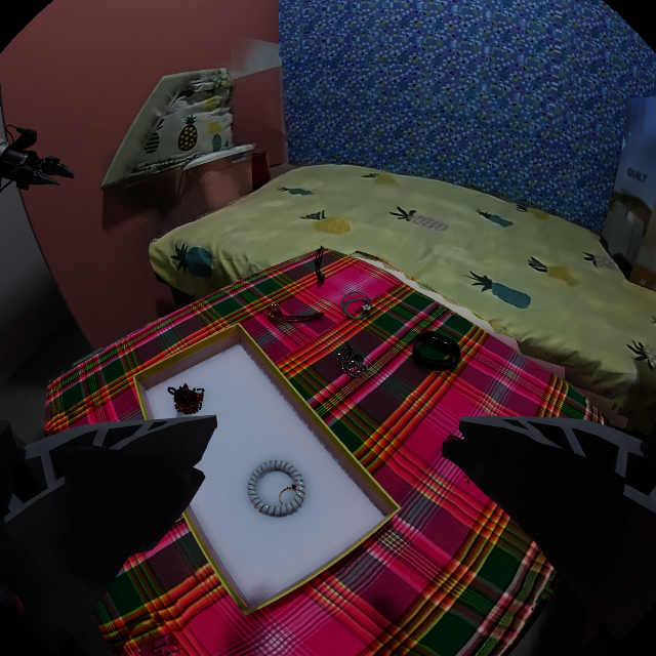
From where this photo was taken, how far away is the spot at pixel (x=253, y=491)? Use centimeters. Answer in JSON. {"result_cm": 23.4}
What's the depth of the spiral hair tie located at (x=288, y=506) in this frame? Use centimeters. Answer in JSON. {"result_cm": 22.3}
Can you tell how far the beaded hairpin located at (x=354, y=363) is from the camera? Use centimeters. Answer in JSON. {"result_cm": 36.4}
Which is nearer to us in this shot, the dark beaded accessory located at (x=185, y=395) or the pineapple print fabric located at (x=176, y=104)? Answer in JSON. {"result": "dark beaded accessory"}
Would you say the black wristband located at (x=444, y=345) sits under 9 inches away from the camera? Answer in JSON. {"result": false}
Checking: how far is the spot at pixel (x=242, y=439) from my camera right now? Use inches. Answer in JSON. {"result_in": 11.2}
